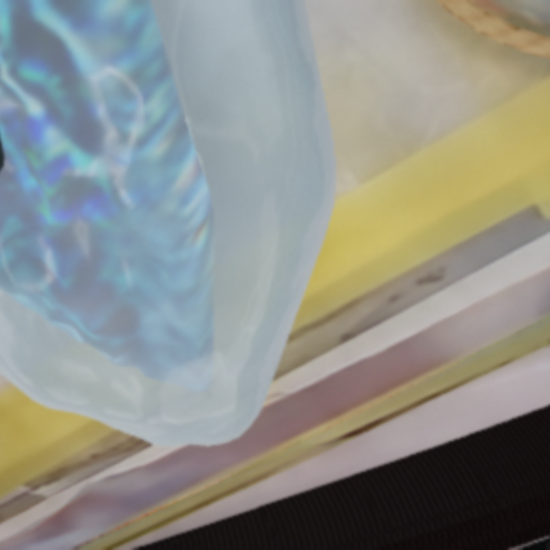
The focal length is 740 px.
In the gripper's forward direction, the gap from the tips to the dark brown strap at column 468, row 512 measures 104 mm.
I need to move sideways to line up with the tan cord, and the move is 60 mm right.
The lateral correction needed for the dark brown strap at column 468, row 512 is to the right.
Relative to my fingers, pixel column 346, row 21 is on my right.
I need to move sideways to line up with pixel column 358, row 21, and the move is 20 mm right.
